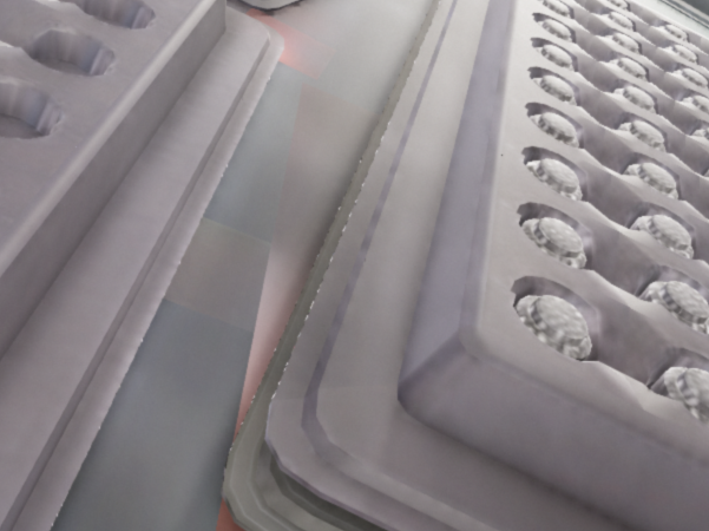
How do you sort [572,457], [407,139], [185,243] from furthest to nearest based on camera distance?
[407,139]
[185,243]
[572,457]

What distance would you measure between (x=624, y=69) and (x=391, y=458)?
0.435 ft

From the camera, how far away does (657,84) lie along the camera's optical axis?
19.0 cm

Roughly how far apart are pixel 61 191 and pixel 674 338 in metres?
0.075

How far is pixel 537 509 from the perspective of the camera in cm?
8.5

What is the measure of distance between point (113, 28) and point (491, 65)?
0.240 feet

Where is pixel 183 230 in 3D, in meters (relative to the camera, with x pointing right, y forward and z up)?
(-0.023, 0.112, 0.005)

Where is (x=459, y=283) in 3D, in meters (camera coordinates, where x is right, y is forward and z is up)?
(0.012, 0.095, -0.002)

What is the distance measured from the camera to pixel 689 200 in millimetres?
145

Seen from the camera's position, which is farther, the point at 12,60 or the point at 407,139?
the point at 407,139

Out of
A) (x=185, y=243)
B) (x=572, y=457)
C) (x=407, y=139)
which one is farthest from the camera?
(x=407, y=139)

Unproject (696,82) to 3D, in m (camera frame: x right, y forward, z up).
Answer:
(0.084, 0.199, 0.045)

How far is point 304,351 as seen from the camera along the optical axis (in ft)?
0.297

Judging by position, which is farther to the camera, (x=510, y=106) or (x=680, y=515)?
(x=510, y=106)

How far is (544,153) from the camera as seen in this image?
0.425 ft

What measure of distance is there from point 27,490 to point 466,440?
4.3 centimetres

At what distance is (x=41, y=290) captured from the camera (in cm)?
9.0

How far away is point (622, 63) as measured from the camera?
18.4 cm

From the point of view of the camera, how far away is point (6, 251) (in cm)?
8.1

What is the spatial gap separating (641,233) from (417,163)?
0.115 feet

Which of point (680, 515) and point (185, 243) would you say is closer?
point (680, 515)

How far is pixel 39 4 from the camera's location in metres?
0.118
